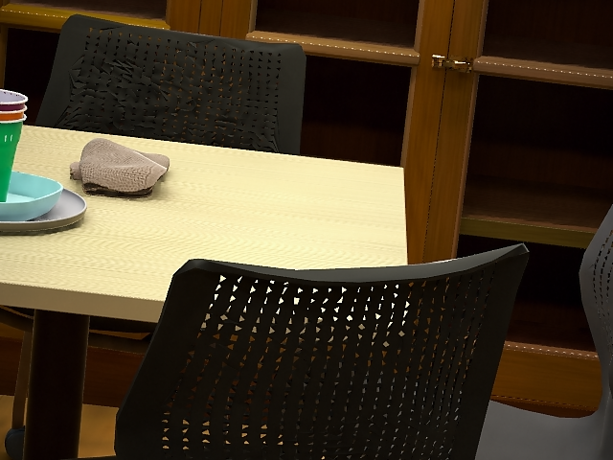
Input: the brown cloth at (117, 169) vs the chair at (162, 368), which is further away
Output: The brown cloth
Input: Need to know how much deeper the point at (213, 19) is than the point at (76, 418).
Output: Roughly 1.03m
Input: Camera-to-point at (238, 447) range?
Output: Roughly 2.08m
